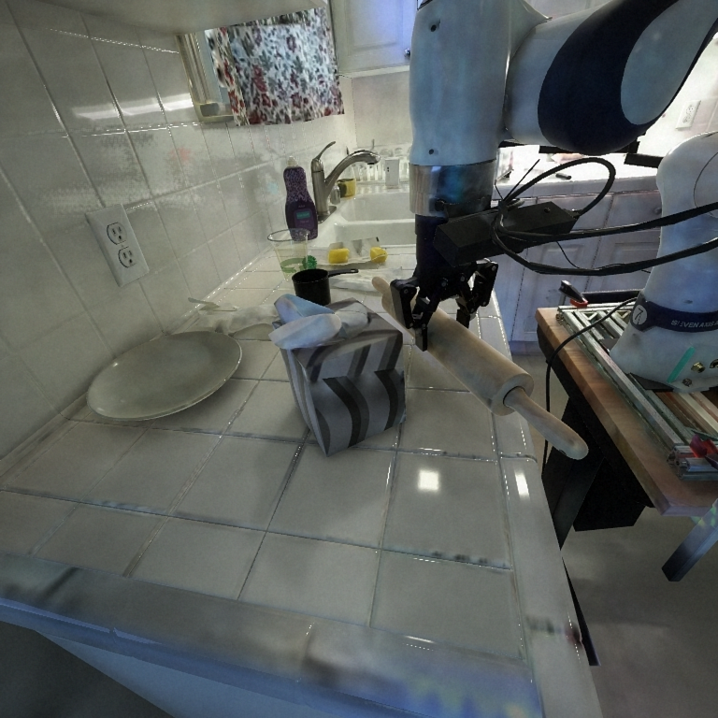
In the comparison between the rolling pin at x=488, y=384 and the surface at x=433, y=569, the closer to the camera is the surface at x=433, y=569.
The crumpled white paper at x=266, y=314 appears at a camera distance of 70 centimetres.
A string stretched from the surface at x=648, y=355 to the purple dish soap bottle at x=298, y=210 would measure 95 centimetres.
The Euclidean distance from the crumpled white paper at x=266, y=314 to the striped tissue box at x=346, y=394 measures 39 centimetres.
